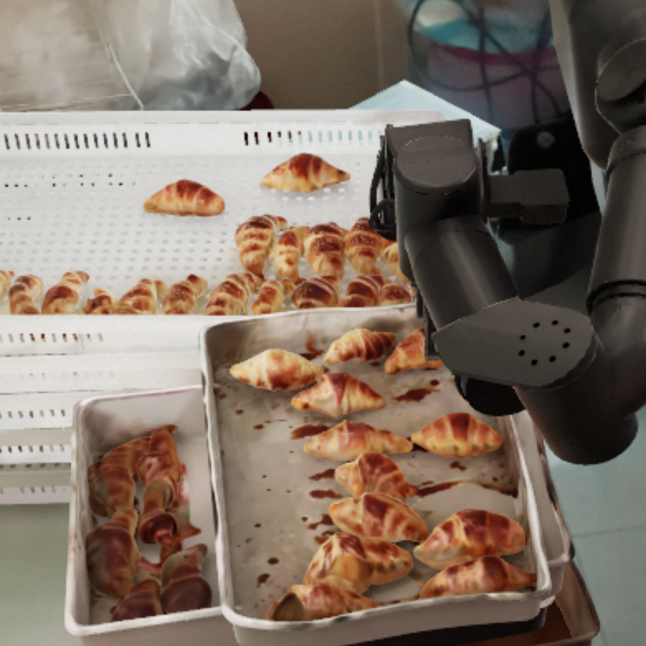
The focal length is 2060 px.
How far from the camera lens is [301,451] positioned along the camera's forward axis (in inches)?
79.93

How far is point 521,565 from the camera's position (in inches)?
74.50

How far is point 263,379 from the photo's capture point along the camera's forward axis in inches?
81.65

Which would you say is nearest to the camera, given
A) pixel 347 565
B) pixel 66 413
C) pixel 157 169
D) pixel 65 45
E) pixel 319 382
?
pixel 347 565

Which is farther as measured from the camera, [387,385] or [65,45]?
[65,45]

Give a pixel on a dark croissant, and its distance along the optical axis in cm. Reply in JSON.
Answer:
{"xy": [116, 559], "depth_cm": 198.3}

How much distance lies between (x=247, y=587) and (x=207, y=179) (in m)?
0.722

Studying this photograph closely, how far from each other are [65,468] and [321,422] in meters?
0.451

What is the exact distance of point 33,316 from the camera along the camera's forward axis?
2.207m

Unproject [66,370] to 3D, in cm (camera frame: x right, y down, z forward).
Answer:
(-27.9, 5.3, 224.2)

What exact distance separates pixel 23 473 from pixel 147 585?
39.5cm

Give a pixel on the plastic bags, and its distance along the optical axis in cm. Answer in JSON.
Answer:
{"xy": [15, 14], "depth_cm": 342.2}

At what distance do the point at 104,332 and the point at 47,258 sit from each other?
210mm

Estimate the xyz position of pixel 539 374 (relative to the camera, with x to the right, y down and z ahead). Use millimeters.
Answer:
(166, 39, 1593)

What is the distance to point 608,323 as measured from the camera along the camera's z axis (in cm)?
164.1

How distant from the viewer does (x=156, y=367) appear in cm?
223.5

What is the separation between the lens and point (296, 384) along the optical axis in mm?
2079

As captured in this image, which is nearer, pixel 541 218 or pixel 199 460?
pixel 541 218

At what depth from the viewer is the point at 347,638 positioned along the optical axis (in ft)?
5.975
